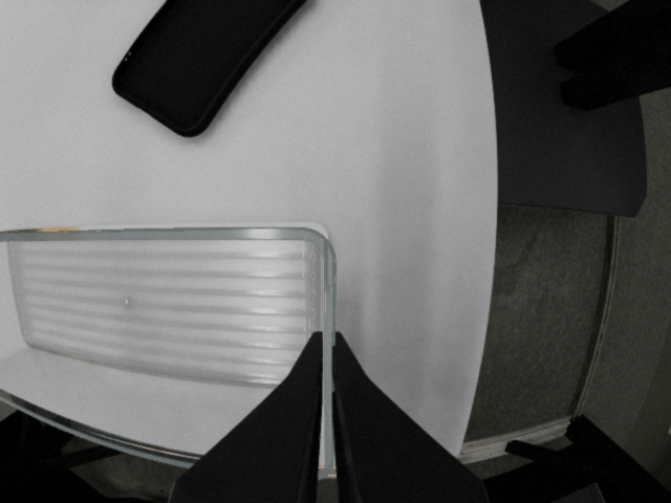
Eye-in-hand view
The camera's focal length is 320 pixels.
Operator: Am I to the right of the black phone case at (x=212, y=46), meaning I should slide left? (Y/N)
Robot: Y.
Operator: Robot, how far up or down in your own frame do you need to shift to line up with the black phone case? Use m.
Robot: 0.116m up.
Operator: Give me the range from the camera to the black phone case. Use m.
Robot: 0.142m.
